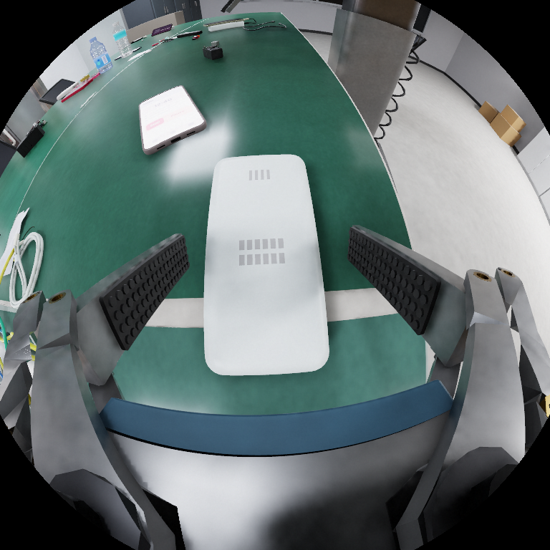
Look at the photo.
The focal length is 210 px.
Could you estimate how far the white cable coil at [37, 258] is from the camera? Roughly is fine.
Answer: 14 cm.
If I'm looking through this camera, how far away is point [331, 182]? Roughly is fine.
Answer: 17 cm.
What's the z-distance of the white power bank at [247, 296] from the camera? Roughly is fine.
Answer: 11 cm.
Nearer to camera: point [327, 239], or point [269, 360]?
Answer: Point [269, 360].
